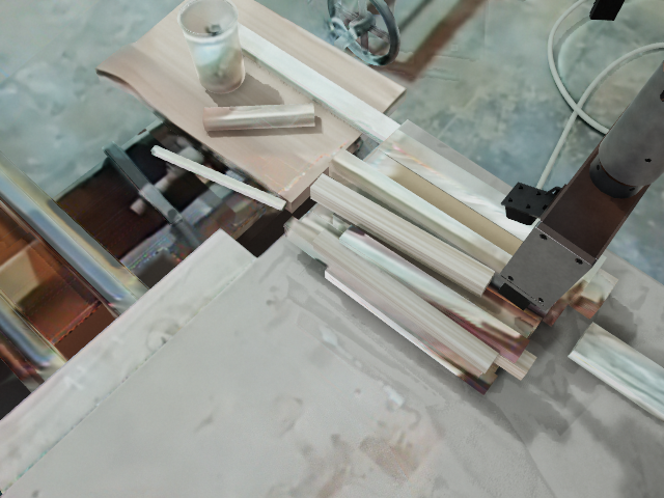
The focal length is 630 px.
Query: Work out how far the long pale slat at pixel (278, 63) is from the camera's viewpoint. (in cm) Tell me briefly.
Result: It's about 126.6cm away.
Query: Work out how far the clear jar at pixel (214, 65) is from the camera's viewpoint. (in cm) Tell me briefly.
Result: It's about 119.2cm away.
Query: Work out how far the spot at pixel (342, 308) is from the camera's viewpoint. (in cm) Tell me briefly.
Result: It's about 65.0cm away.
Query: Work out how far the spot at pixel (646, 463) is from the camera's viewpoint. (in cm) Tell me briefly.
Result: It's about 57.2cm away.
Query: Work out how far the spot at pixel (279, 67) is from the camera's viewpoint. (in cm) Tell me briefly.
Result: It's about 126.2cm away.
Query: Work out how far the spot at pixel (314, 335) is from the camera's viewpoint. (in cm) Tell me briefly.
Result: It's about 63.5cm away.
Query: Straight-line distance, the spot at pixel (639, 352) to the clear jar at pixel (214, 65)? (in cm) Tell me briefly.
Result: ~90.0cm
